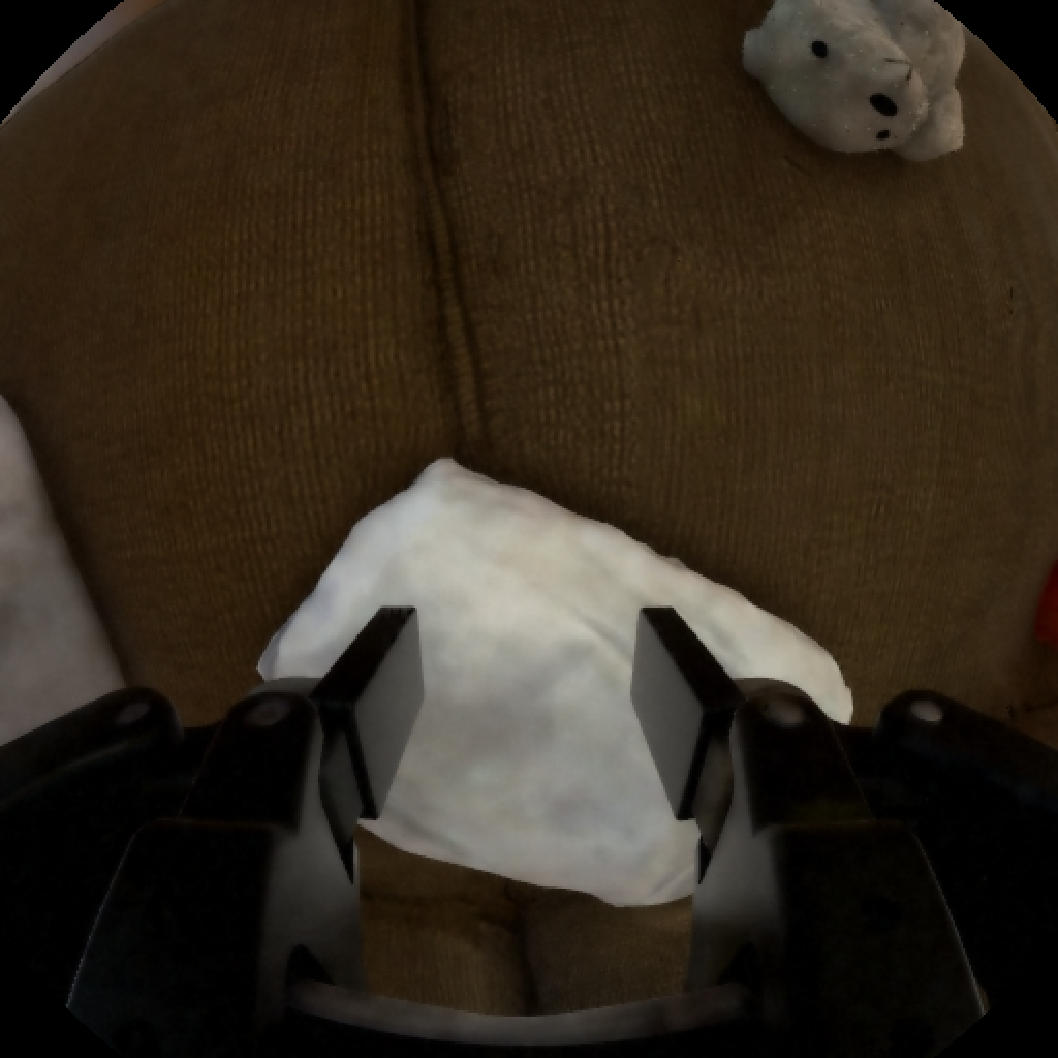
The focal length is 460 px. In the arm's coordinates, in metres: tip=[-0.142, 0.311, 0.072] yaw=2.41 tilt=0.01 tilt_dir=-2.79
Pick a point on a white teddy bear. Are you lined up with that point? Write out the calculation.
White teddy bear: pixel (802, 94)
Going straight down, the gripper lands at: (527, 601)
Error right in the image ≈ 0.101 m
Error up in the image ≈ 0.181 m
Image right, in the arm's axes = (cos(yaw), sin(yaw)) = (cos(2.41), sin(2.41)) = (-0.744, 0.668)
Image up, in the arm's axes = (-sin(yaw), cos(yaw)) = (-0.668, -0.744)
Move = error right * image right + error up * image up = 0.101 * (-0.744, 0.668) + 0.181 * (-0.668, -0.744) = (-0.196, -0.067) m
Target = tip + move = (-0.142, 0.311) + (-0.196, -0.067) = (-0.338, 0.244) m
Distance to move = sqrt((-0.196)^2 + (-0.067)^2) = 0.207 m
Lined up (within 0.02 m)? 0.207 >= 0.02, so no
